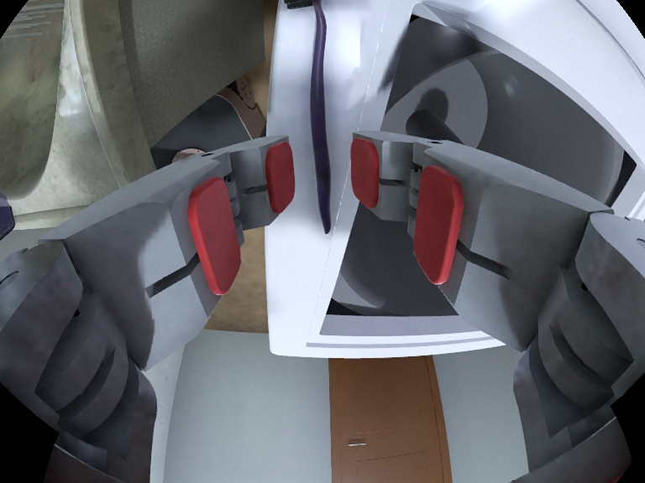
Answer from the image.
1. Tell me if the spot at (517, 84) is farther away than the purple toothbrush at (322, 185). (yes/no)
yes
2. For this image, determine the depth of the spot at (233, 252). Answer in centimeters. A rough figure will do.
about 8 cm
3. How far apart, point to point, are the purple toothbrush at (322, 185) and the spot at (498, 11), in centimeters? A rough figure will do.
about 17 cm
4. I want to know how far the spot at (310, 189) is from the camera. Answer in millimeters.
about 187 mm
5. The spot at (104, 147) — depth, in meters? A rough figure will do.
about 0.17 m
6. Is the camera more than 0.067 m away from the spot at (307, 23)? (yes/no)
yes
